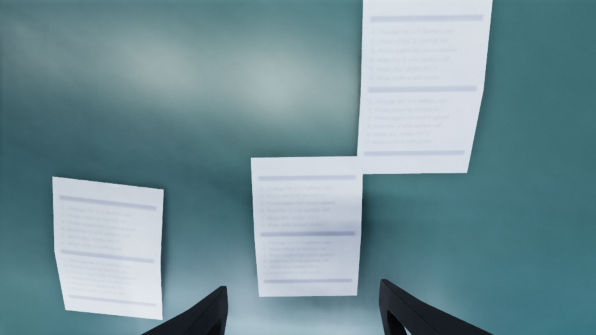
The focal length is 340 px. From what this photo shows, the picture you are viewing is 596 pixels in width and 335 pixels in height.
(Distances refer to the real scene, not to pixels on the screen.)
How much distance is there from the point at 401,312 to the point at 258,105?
11.0cm

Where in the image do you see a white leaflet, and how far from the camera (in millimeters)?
(102, 256), 187 millimeters

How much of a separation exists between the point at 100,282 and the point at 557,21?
26.8cm

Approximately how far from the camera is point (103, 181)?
0.179 m

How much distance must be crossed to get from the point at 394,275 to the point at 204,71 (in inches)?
5.94

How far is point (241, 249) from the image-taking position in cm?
19.1

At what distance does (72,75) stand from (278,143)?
0.103 meters

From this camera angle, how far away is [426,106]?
0.532ft

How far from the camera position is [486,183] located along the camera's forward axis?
0.588 feet

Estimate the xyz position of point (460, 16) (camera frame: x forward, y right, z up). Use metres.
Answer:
(0.152, 0.072, 0.067)

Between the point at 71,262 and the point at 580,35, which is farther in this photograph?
the point at 71,262

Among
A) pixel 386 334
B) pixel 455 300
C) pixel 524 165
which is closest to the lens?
pixel 386 334

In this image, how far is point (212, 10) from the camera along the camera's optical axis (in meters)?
0.154

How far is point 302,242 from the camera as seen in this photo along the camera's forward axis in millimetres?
184

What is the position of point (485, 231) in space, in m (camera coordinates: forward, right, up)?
(0.188, 0.103, -0.035)

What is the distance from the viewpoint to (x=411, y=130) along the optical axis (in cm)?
16.7

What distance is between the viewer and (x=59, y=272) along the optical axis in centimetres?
19.1

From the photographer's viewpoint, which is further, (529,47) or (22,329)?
(22,329)
